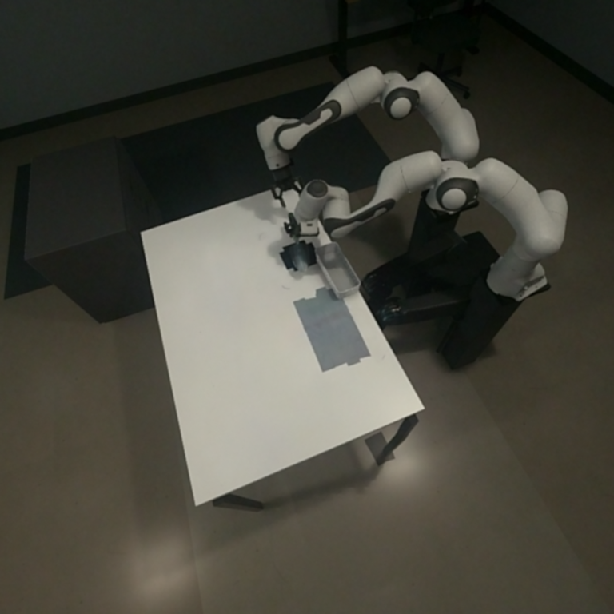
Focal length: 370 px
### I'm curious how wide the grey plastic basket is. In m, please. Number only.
0.11

